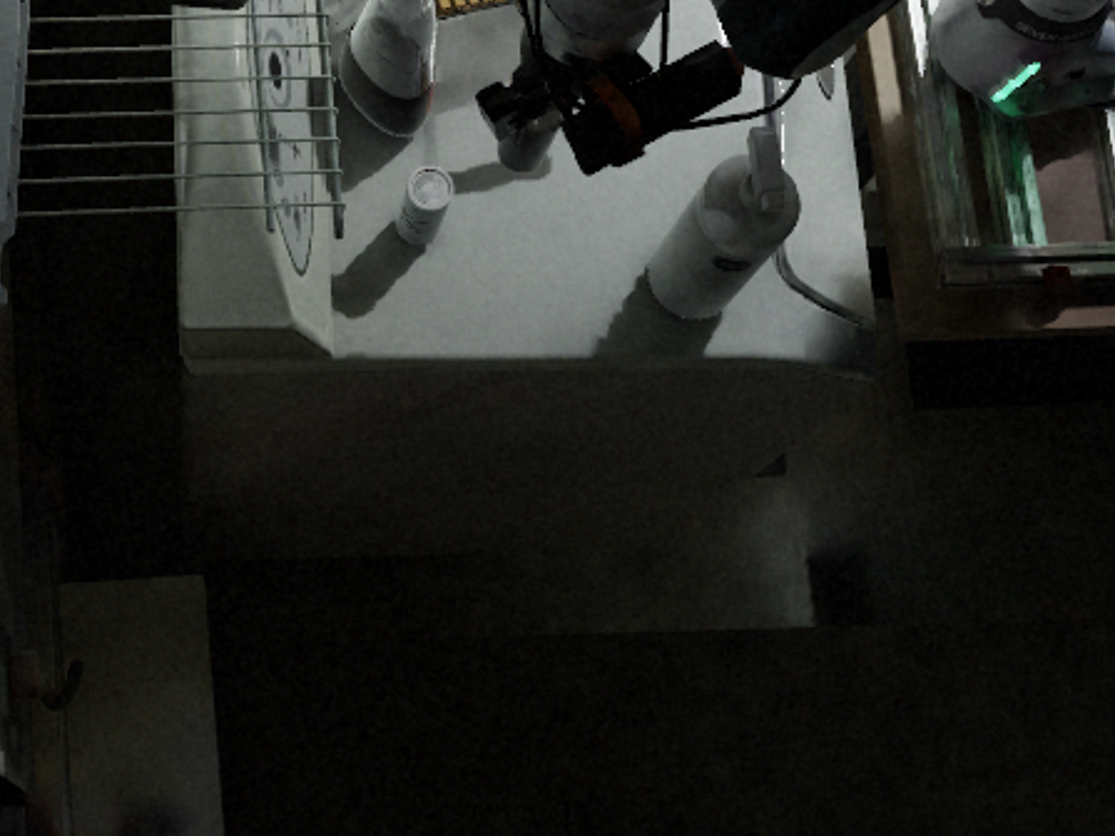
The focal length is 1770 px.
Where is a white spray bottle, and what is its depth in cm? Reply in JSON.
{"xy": [708, 272], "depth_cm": 154.0}
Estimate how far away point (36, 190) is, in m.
2.395
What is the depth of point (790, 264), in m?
1.700
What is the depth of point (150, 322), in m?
2.529
